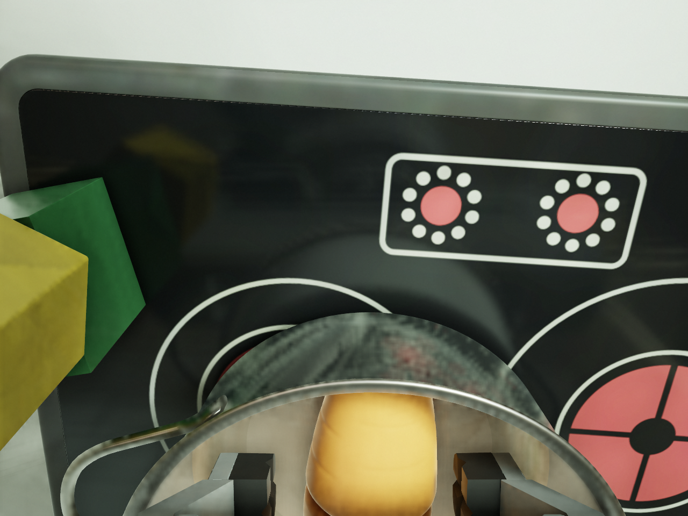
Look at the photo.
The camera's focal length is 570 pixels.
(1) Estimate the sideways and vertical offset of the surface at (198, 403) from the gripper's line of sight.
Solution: left: 0.051 meters / up: 0.012 meters
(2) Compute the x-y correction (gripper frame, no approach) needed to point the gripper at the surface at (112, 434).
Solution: left: 0.080 meters / up: 0.001 meters
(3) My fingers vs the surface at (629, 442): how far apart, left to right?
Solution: right: 0.084 meters
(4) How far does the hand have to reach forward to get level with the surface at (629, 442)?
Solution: 0.021 meters
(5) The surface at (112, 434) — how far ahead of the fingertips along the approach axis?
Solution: 0.025 meters
